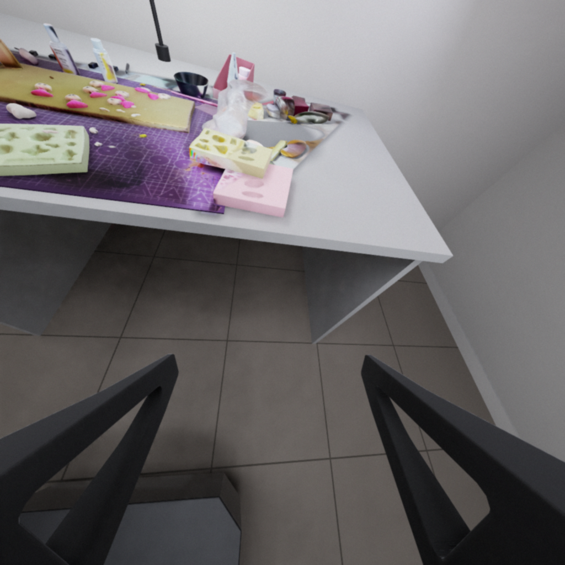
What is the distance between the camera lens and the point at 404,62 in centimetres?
67.9

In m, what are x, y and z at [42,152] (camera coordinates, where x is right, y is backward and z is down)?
(-0.350, -0.285, -0.190)

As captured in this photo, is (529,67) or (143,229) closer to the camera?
(529,67)

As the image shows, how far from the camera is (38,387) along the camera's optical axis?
71.4cm

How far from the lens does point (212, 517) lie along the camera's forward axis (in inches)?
18.59

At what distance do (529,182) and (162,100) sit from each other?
153.5 cm

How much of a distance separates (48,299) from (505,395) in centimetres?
212.5

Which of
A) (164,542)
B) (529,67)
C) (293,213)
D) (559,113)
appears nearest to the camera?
(293,213)

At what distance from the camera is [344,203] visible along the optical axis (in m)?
0.39

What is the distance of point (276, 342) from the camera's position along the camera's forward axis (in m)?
0.97

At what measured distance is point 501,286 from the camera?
39.44 inches

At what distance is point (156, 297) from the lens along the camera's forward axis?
3.184 feet

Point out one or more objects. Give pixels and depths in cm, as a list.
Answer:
- pale green silicone mold (62, 149): 29.1 cm
- black container (190, 85): 48.1 cm
- olive board (17, 79): 37.4 cm
- light pink silicone mold (272, 195): 32.9 cm
- yellow silicone block mold (234, 149): 34.4 cm

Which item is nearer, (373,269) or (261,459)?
(373,269)

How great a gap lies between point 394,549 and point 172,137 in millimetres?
1390

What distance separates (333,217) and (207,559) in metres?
0.79

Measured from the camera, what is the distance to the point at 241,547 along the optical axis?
0.61 meters

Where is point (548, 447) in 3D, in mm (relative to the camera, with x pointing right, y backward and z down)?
(1104, -810, 683)
